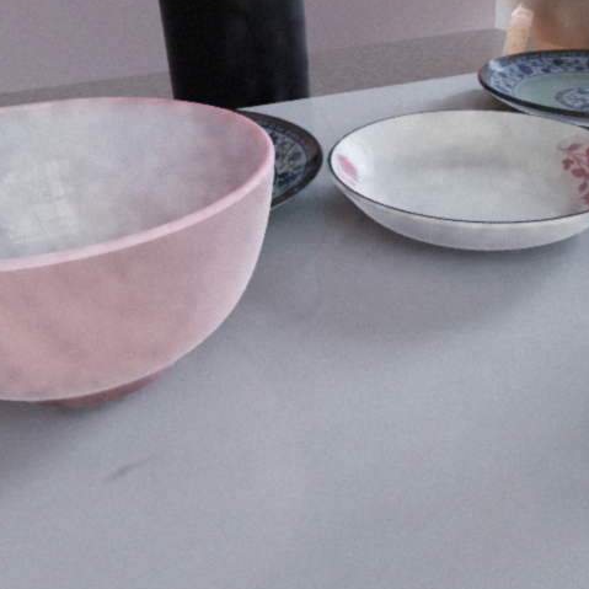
the white plate @ column 419, row 182 depth estimate: 42 cm.
the large pink bowl @ column 25, row 237 depth estimate: 33 cm.
the spot at pixel column 15, row 370 depth estimate: 23 cm.
the spot at pixel column 225, row 166 depth estimate: 31 cm.
the spot at pixel column 418, row 483 depth estimate: 23 cm.
the spot at pixel column 573, row 79 depth estimate: 59 cm.
